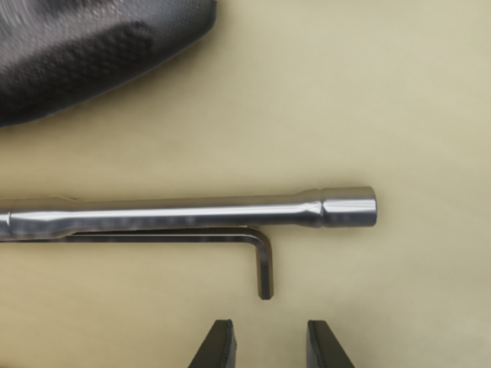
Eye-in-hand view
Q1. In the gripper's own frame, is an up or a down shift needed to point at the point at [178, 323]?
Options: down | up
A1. down

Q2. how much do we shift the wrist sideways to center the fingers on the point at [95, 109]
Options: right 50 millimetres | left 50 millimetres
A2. left 50 millimetres

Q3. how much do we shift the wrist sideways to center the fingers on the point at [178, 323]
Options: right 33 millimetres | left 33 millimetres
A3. left 33 millimetres

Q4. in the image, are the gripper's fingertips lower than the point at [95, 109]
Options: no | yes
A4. yes

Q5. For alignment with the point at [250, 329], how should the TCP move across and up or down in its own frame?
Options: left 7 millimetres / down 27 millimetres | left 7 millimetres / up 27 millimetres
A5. left 7 millimetres / down 27 millimetres

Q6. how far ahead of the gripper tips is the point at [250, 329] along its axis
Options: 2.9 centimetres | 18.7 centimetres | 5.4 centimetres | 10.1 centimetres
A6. 2.9 centimetres

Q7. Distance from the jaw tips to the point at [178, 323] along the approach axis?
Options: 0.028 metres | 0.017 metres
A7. 0.028 metres

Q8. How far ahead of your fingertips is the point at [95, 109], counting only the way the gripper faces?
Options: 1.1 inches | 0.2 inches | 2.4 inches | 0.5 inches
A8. 1.1 inches

